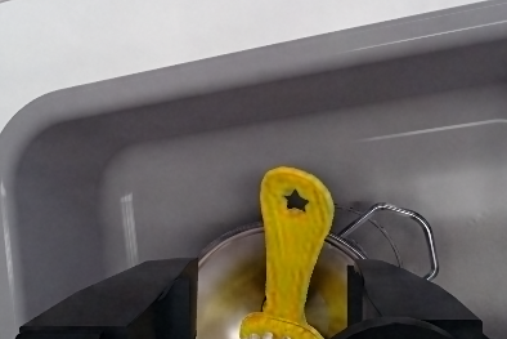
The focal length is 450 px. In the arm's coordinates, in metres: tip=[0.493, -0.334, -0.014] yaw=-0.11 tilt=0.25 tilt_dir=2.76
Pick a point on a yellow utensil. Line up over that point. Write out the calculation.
Yellow utensil: pixel (301, 246)
Where the gripper would land: (313, 261)
Gap right in the picture: about -0.005 m
Gap up in the picture: about 0.006 m
Picture right, in the arm's axes = (cos(yaw), sin(yaw)) = (cos(-0.11), sin(-0.11)) = (0.994, -0.110)
Picture up, in the arm's axes = (-sin(yaw), cos(yaw)) = (0.110, 0.994)
Move = gap right * picture right + gap up * picture up = -0.005 * (0.994, -0.110) + 0.006 * (0.110, 0.994) = (-0.004, 0.007) m
Goal = tip + move = (0.493, -0.334) + (-0.004, 0.007) = (0.489, -0.327) m
Distance to move = sqrt((-0.004)^2 + 0.007^2) = 0.008 m
Lined up to begin with (within 0.02 m)? 0.008 < 0.02, so yes
